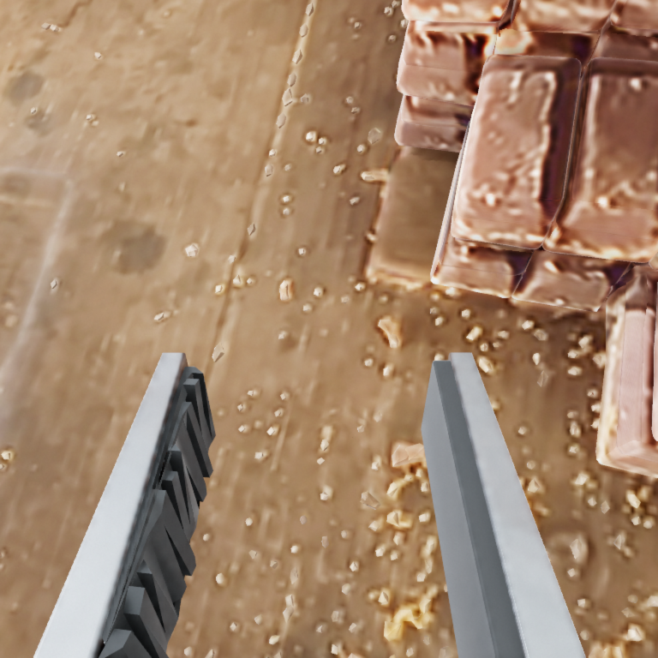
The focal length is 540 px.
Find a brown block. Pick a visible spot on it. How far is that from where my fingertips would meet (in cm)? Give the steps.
Where the fingertips would meet: at (317, 395), depth ≈ 9.9 cm
Brown block: at (502, 159), depth ≈ 15.6 cm
Forward = object depth − fingertip depth = 15.6 − 9.9 = 5.7 cm
Right of the fingertips ≈ 5.3 cm
Down from the fingertips ≈ -6.1 cm
Straight-line distance = √(forward² + right² + down²) = √(5.7² + 5.3² + (-6.1)²) = 9.9 cm
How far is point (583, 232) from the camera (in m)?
0.16
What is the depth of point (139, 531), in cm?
6.8
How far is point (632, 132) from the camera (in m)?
0.15
